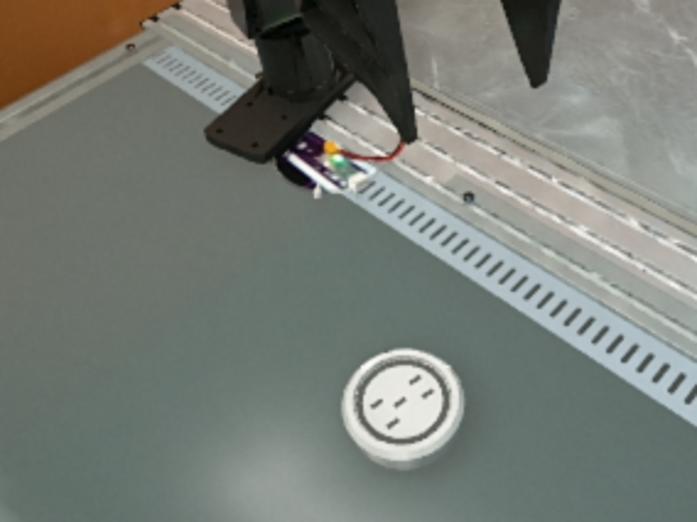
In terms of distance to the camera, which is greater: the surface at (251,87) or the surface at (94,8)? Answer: the surface at (94,8)
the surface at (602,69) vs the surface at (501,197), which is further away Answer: the surface at (602,69)
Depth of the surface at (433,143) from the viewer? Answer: approx. 536 millimeters
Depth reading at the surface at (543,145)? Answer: approx. 510 millimeters
